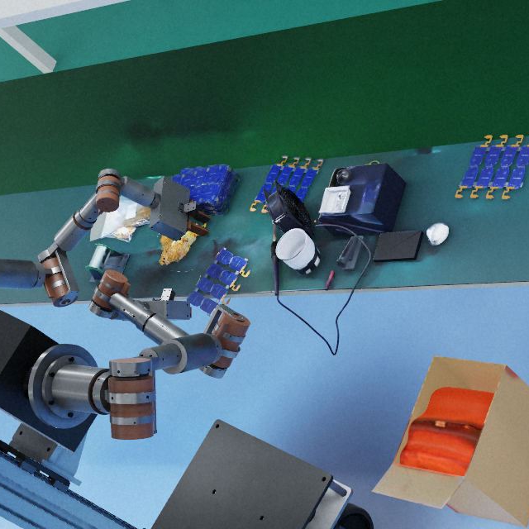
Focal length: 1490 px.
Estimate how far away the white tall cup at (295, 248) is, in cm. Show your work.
True size ≈ 10.9 cm
Edges: (282, 236), (315, 268)
Size in the image = √((315 − 282)² + (268 − 236)²) = 46 px
Depth = focal length × true size ÷ size in the image = 1490 × 10.9 ÷ 46 = 353.1 cm
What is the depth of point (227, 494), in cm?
383.7
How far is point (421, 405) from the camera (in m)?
3.721
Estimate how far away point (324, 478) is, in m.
3.685
